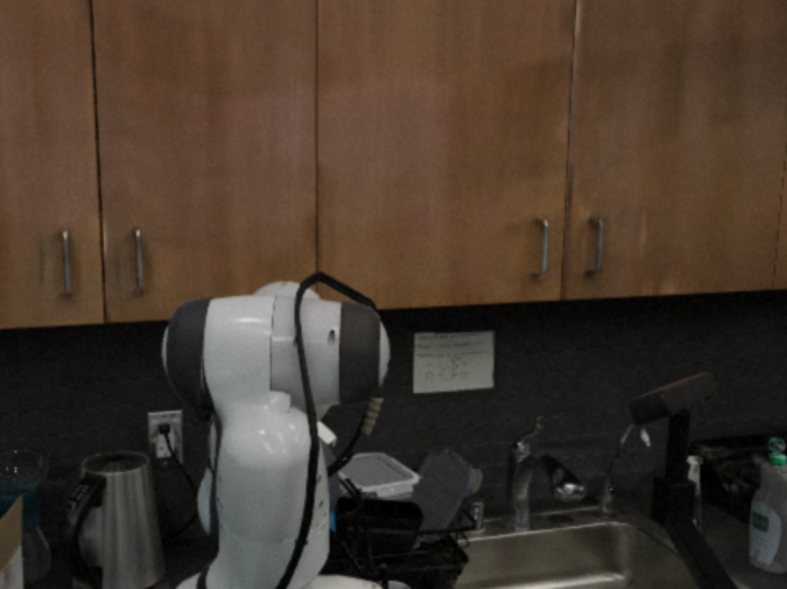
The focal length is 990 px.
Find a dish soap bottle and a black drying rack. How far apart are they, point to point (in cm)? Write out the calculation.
Dish soap bottle: at (777, 538), depth ≈ 181.7 cm
Black drying rack: at (445, 560), depth ≈ 182.4 cm
Gap across the image ≈ 61.2 cm
Depth gap = 182.4 − 181.7 = 0.7 cm
Total distance = √(gap across the image² + depth gap²) = √(61.2² + 0.7²) = 61.2 cm
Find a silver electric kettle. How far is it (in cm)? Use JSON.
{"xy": [111, 563], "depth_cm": 168.3}
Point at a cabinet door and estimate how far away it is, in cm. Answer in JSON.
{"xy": [10, 79], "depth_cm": 144.3}
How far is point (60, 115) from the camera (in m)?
1.473
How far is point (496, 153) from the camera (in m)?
1.688
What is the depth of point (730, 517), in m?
2.100
